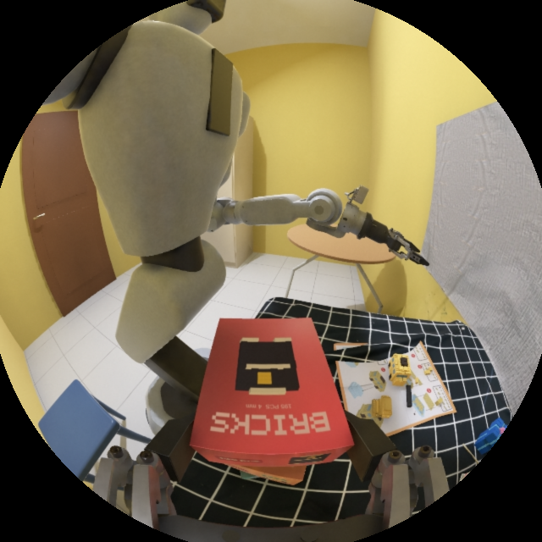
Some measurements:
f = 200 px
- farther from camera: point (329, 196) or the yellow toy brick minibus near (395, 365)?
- Point (329, 196) is farther.
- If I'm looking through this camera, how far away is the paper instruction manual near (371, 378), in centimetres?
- Close to 23.9 cm.
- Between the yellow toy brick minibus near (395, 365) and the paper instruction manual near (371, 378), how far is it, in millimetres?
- Estimated: 41 mm.
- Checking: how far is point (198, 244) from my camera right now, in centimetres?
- 32.7 cm from the camera.
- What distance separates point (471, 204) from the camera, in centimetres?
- 33.3 cm or so.
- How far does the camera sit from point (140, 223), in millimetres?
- Estimated at 211 mm.
